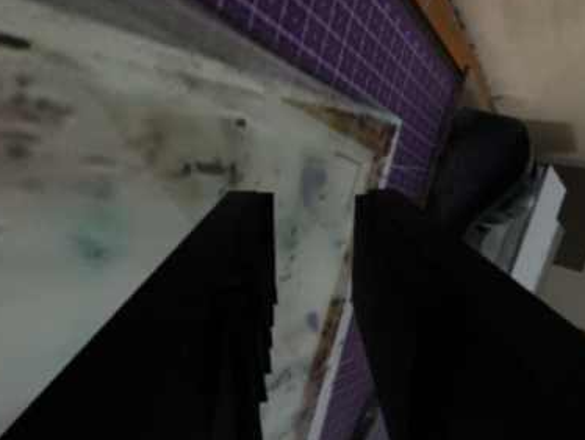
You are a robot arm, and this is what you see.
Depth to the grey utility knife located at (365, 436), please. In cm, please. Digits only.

22.9

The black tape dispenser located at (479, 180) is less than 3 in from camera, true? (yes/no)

no

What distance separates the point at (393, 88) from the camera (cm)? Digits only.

15.6

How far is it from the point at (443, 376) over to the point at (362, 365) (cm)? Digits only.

19.3

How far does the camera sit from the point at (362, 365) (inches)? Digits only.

8.4

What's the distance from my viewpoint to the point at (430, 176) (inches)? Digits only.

8.1

